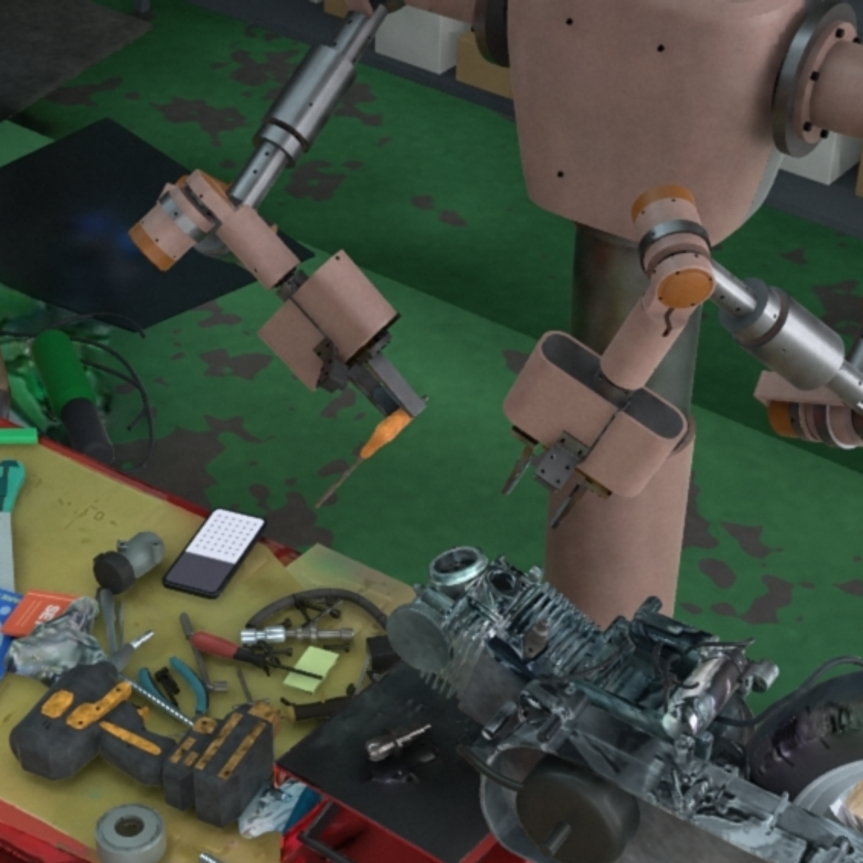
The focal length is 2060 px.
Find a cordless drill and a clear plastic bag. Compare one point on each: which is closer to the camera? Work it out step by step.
Cordless drill: pixel (203, 772), depth ≈ 218.5 cm
Clear plastic bag: pixel (67, 639), depth ≈ 240.9 cm
Depths: 218.5 < 240.9
Closer to the camera: cordless drill
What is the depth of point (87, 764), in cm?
229.8
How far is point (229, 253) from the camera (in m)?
2.186
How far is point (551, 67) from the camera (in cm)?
223.4
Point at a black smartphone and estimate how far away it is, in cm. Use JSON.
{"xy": [237, 537], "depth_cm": 261.0}
